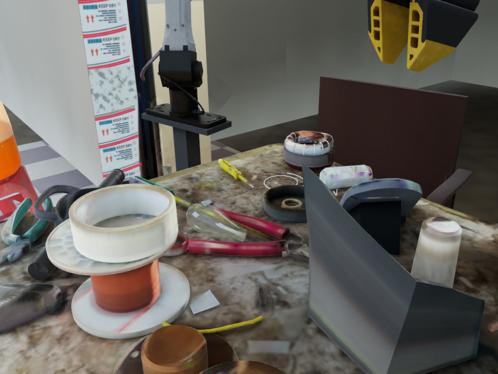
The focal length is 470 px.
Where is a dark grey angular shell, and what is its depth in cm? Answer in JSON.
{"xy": [388, 302], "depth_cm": 36.2}
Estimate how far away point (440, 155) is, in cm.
124.6
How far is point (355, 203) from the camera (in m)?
0.584
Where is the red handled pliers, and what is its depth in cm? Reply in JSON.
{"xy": [252, 249], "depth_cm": 56.1}
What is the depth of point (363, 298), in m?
0.394
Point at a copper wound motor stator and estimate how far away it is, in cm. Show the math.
Pixel: (299, 149)
Edge pixels: (283, 150), (334, 150)
Span in pixels = 334 − 283 = 51 px
Real span ≈ 8.5 cm
Distance = focal length × real span / span in pixels = 470 × 8.5 / 51 = 78.3 cm
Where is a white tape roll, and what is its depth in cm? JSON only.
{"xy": [118, 201], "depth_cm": 48.6}
